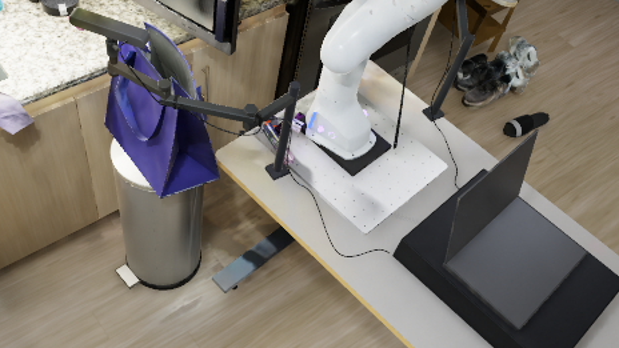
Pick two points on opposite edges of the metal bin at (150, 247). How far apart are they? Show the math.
Real size ≈ 26.9 cm
Edges: (120, 214), (202, 214)
Size in pixels = 202 − 120 = 82 px
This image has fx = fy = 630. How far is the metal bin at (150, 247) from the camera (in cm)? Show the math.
Depth = focal length × real size / size in pixels = 630 × 26.9 / 82 = 206.7 cm
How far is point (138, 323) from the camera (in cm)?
229.9
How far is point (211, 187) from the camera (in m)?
2.67
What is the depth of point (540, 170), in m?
3.00
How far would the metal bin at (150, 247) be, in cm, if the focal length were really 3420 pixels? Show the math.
Depth = focal length × real size / size in pixels = 3420 × 26.9 / 82 = 1121.9 cm
